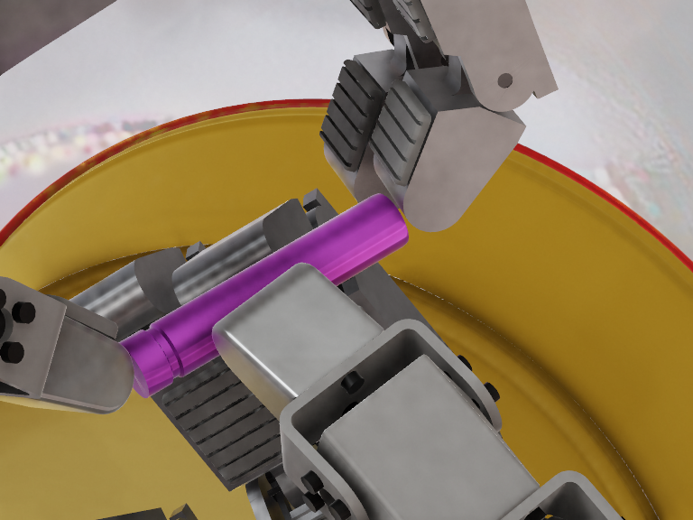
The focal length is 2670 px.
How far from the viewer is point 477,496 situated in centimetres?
45.4

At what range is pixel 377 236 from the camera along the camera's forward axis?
0.507 meters

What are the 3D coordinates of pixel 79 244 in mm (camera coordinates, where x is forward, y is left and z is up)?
(781, 78, 5)

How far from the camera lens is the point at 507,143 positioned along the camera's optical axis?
0.507 m

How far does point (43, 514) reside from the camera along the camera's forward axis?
760 mm

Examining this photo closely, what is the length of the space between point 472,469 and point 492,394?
0.016 meters

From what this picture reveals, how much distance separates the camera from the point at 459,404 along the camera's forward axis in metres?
0.460

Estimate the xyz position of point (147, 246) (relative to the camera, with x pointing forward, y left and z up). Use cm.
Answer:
(81.3, 6.1, 0.4)

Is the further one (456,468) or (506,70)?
(506,70)

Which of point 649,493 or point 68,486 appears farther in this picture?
point 649,493

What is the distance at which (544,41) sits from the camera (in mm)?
911

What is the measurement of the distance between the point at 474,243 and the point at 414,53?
29.4cm

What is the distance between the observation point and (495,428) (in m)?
0.466

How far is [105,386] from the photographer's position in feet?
1.586

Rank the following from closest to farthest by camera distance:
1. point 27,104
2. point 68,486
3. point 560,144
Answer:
point 68,486, point 27,104, point 560,144

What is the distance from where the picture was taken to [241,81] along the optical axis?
858 mm

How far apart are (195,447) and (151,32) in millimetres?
298

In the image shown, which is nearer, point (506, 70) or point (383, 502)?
point (383, 502)

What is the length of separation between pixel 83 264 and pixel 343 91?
10.68 inches

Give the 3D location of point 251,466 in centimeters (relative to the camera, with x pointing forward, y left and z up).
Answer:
(57.8, 2.1, -4.5)

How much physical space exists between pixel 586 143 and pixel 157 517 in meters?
0.373

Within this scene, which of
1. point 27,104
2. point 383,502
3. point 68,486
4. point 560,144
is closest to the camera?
point 383,502

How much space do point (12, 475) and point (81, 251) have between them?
0.071m
